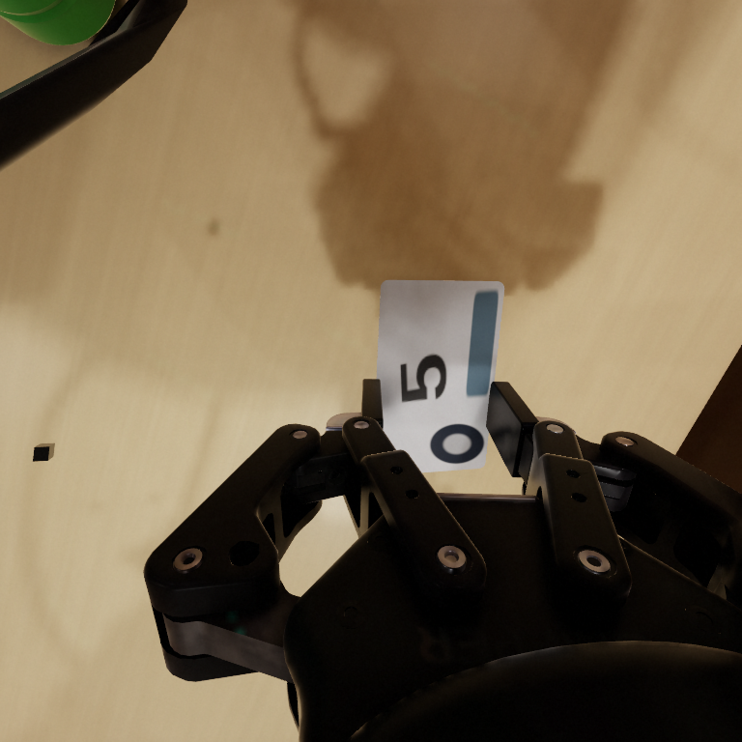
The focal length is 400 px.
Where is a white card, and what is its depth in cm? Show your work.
Pixel: (451, 337)
Edge pixels: (433, 471), (442, 280)
Size in pixels = sqrt((442 - 433)^2 + (471 - 280)^2) = 191 px
Real size ≈ 8.3 cm
Depth = focal length * real size / size in pixels = 400 * 8.3 / 191 = 17.4 cm
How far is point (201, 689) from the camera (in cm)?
28.9
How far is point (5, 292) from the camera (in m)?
0.23
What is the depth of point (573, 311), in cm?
22.7
